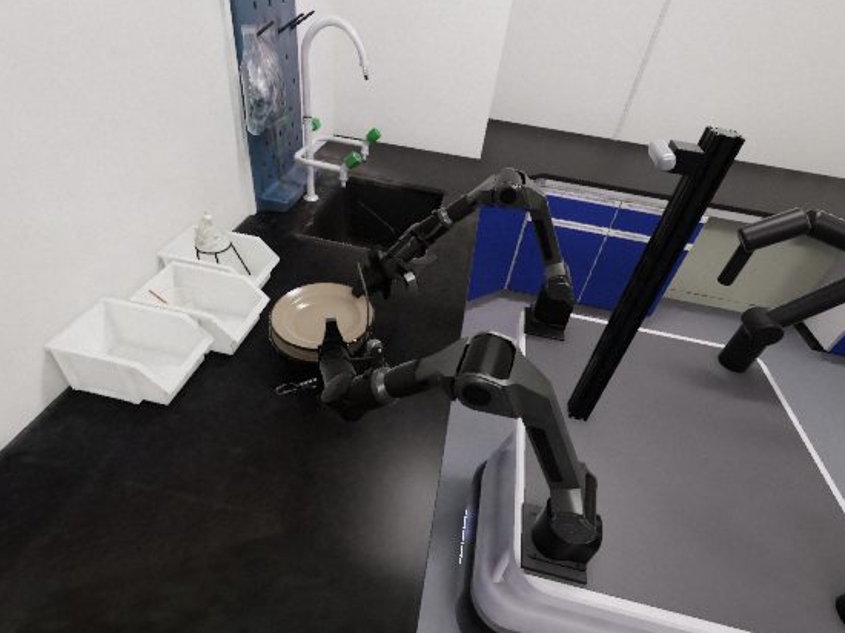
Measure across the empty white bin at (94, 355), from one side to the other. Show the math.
Physical size ≈ 19.3 cm
Edge pixels: (115, 397), (138, 303)
Apparent size = √((138 − 115)² + (397 − 303)²) = 97 px
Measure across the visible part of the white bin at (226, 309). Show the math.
Physical size ≈ 24.2 cm
Edge pixels: (161, 270), (250, 331)
Apparent size = √((250 − 161)² + (331 − 270)²) = 108 px
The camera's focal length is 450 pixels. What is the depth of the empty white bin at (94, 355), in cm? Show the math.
Distance from the camera = focal length × physical size ÷ apparent size = 450 × 19.3 ÷ 97 = 89.5 cm
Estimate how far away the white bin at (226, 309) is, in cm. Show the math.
Distance from the camera = focal length × physical size ÷ apparent size = 450 × 24.2 ÷ 108 = 100.8 cm
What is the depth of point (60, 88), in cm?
75.8
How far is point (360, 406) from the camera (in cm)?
67.7
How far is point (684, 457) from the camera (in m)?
0.934
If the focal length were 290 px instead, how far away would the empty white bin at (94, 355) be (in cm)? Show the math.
Distance from the camera = focal length × physical size ÷ apparent size = 290 × 19.3 ÷ 97 = 57.7 cm
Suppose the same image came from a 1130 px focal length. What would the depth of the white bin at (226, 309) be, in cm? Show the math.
Distance from the camera = focal length × physical size ÷ apparent size = 1130 × 24.2 ÷ 108 = 253.2 cm
